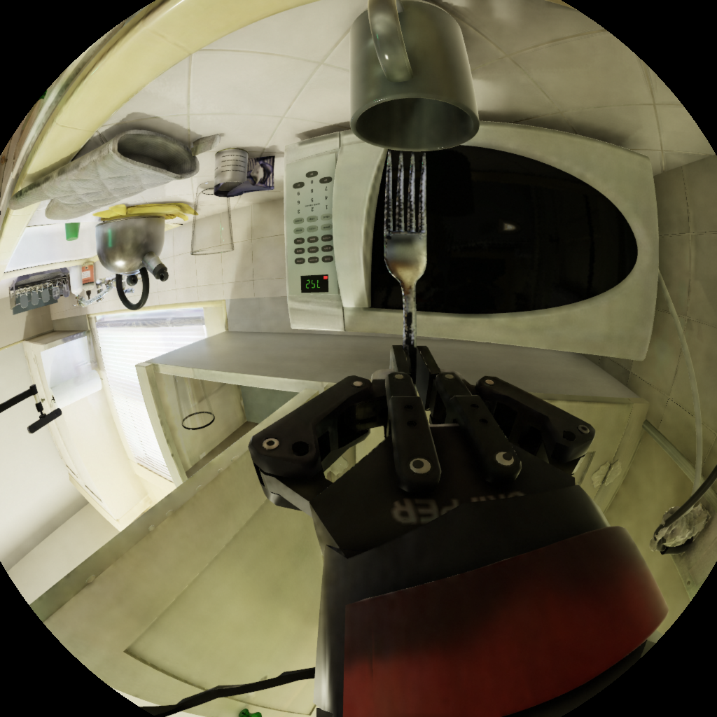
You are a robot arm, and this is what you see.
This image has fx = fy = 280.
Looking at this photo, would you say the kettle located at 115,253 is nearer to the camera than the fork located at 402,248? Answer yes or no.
No
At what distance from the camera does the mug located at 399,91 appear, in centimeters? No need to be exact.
10
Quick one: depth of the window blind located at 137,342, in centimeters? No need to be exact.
93
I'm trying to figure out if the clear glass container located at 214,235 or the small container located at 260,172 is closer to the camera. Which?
small container
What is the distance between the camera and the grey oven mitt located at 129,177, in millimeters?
206
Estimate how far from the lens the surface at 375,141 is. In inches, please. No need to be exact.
6
